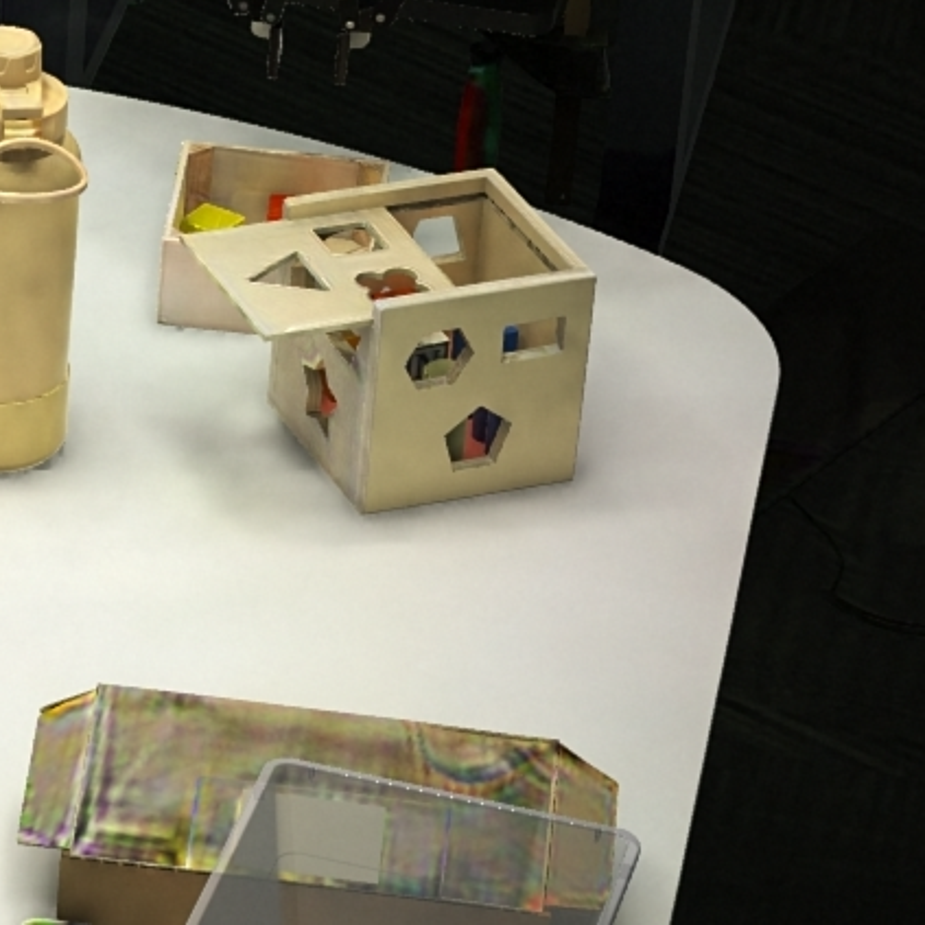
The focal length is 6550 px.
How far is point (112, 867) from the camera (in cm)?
345.6
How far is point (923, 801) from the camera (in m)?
4.95
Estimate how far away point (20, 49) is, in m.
3.80
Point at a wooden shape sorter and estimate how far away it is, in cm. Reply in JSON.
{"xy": [407, 431], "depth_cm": 383.9}
